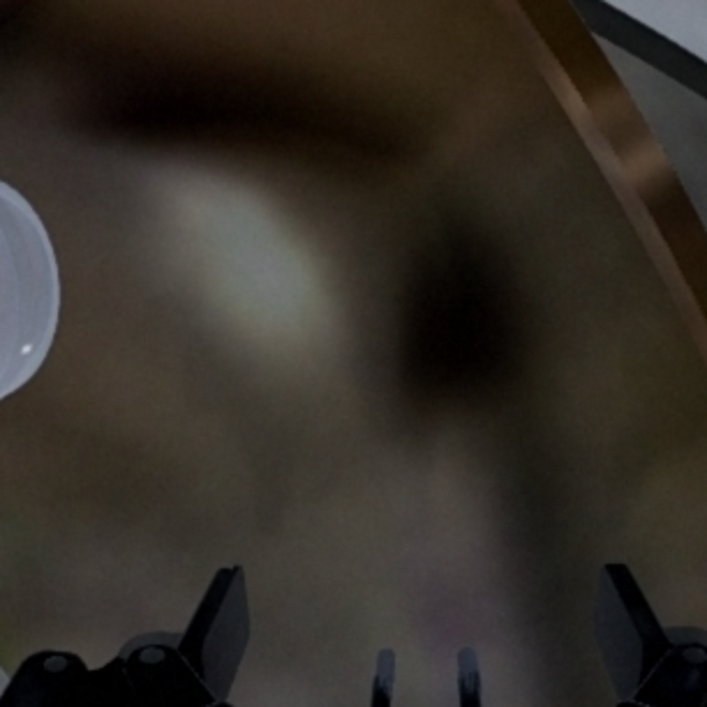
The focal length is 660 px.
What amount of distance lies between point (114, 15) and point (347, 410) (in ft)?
0.391

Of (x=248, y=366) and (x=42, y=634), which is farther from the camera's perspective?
(x=42, y=634)

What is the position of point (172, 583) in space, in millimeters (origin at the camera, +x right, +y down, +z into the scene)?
(-53, 67, 180)

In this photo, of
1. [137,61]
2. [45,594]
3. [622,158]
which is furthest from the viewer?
[45,594]

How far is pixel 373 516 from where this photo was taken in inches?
6.66

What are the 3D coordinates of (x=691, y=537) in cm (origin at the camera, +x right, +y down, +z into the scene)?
(9.4, 5.3, 16.3)

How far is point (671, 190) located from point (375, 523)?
0.110 metres

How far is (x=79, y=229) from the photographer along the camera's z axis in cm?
16.1

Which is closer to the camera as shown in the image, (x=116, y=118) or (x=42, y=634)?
(x=116, y=118)

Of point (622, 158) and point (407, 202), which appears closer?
point (622, 158)

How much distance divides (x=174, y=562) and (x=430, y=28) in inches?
6.18

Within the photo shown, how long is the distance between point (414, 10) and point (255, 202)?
0.060 metres

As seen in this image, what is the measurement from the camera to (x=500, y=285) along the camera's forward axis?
0.154 m

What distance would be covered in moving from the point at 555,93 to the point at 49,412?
15.7 centimetres

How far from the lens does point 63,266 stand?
0.163m

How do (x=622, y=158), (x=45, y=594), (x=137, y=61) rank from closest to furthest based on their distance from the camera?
1. (x=622, y=158)
2. (x=137, y=61)
3. (x=45, y=594)

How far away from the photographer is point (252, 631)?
181 millimetres

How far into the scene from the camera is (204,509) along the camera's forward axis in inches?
6.83

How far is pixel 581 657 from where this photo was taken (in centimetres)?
17.4

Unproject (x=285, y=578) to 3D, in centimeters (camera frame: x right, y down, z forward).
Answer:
(-2.0, 6.2, 17.6)

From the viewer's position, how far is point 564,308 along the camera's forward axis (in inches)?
6.03

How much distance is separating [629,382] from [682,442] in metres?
0.024

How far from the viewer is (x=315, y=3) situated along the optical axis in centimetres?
14.3
